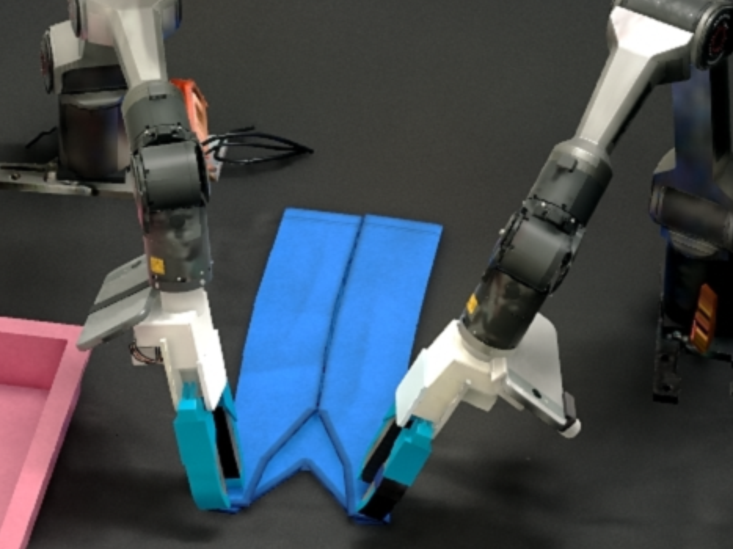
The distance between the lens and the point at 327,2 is 5.08 metres.
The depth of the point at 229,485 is 4.44 metres.
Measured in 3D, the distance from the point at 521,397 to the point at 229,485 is 0.31 metres.
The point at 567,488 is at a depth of 4.47 metres.
